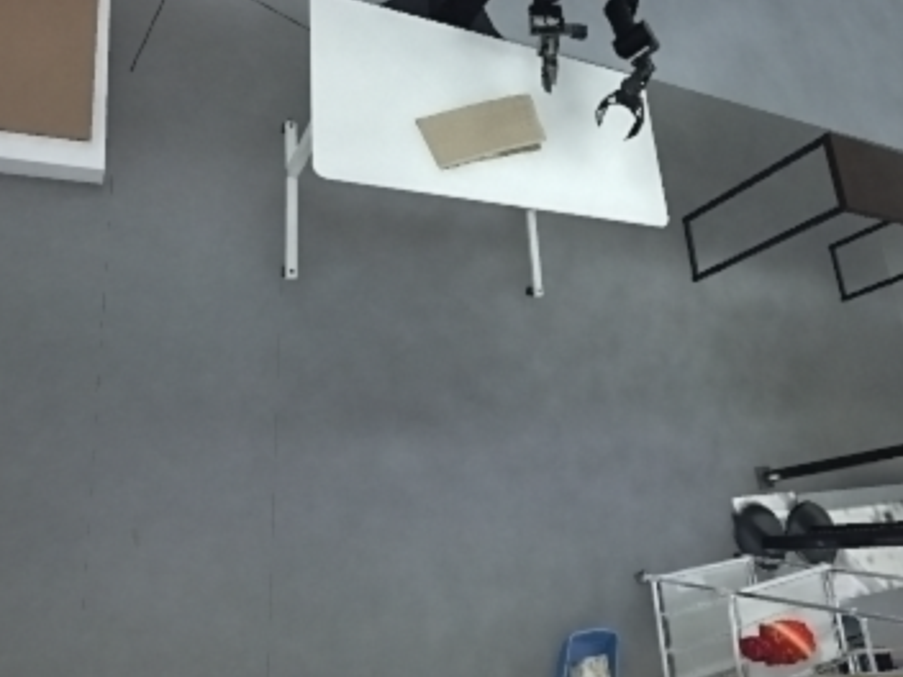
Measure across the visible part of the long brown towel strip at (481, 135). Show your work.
True size ≈ 18.4 cm
Endpoints: (475, 102), (487, 161)
Size in pixels = √((487 - 475)² + (161 - 102)²) = 60 px
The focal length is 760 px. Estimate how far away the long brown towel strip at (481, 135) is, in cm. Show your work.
Depth = focal length × true size / size in pixels = 760 × 18.4 / 60 = 233.1 cm
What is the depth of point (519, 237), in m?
3.246
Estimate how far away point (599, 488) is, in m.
3.031
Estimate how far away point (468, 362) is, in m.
2.913
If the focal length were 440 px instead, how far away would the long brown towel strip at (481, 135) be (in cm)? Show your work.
Depth = focal length × true size / size in pixels = 440 × 18.4 / 60 = 134.9 cm
